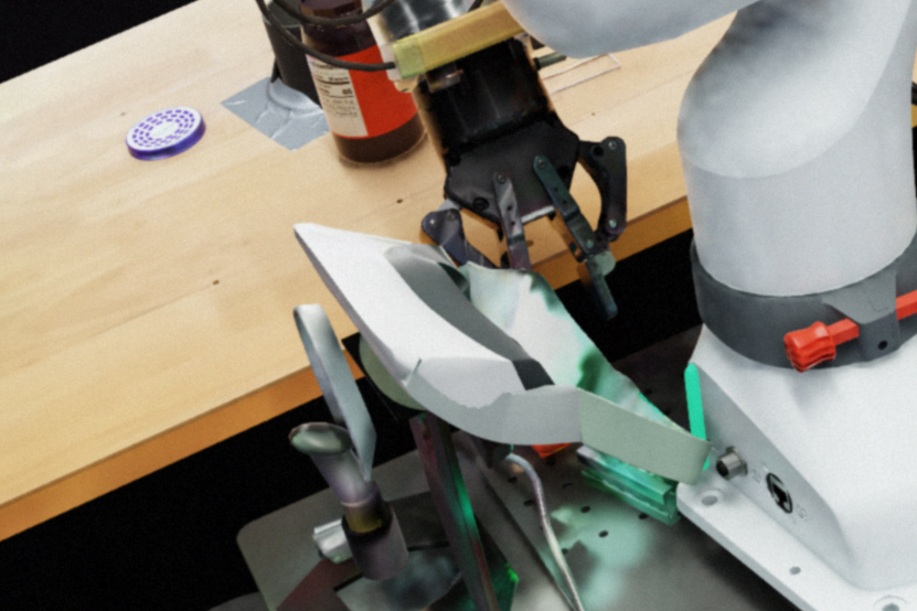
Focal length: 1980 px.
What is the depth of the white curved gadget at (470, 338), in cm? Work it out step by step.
Real span ≈ 22.7 cm
Edges: (307, 222), (661, 476)
Span in the image = sqrt((661 - 307)^2 + (476 - 222)^2) = 436 px
Distance = focal length * real span / span in the image = 1980 * 22.7 / 436 = 103.1 cm
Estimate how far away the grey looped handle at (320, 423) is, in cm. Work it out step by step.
Real span ≈ 4.8 cm
Edges: (289, 436), (365, 405)
Span in the image = sqrt((365 - 289)^2 + (436 - 405)^2) = 82 px
Distance = focal length * real span / span in the image = 1980 * 4.8 / 82 = 115.9 cm
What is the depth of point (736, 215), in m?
0.946
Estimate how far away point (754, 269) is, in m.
0.963
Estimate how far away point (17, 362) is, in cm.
141.2
